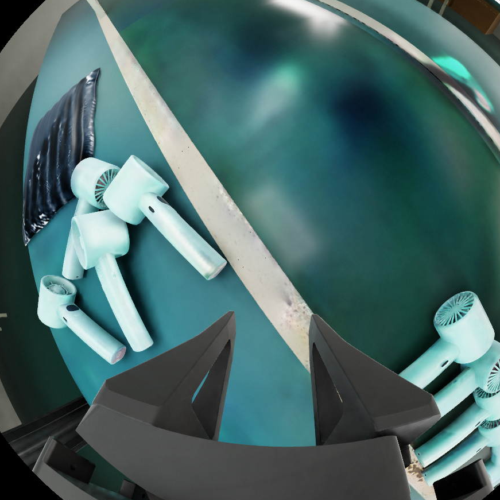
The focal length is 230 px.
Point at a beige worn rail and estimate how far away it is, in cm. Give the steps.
Position in the image: (185, 162)
Opposite edges: (185, 193), (214, 173)
Apparent size = sqrt((214 - 185)^2 + (193 - 173)^2) = 35 px
Actual size: about 3.7 cm
Distance from the camera = focal length * actual size / apparent size = 230 * 3.7 / 35 = 24.3 cm
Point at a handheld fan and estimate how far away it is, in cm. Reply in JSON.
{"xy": [139, 198], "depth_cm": 18.8}
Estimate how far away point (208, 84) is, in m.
0.25
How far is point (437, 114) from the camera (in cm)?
21.8
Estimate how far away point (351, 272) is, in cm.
20.4
